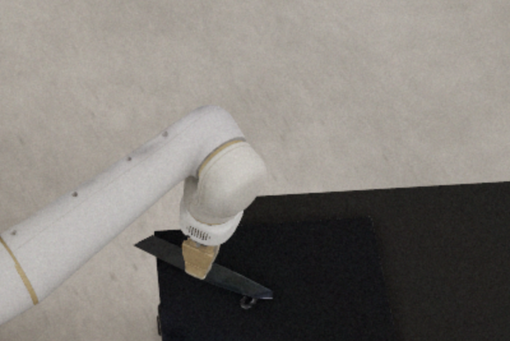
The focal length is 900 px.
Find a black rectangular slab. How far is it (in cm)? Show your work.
Position in the image: (339, 277)
Edge pixels: (160, 311), (386, 289)
Apparent span = √((386 - 160)² + (311 - 289)²) = 227 px
Real span ≈ 35.9 cm
Distance from the camera = focal length × real span / apparent span = 900 × 35.9 / 227 = 142.3 cm
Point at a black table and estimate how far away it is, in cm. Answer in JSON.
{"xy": [500, 248], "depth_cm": 153.0}
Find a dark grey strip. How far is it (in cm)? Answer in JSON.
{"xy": [253, 290], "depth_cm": 138.5}
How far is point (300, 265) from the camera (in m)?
1.441
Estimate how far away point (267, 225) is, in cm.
146.3
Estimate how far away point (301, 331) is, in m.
1.391
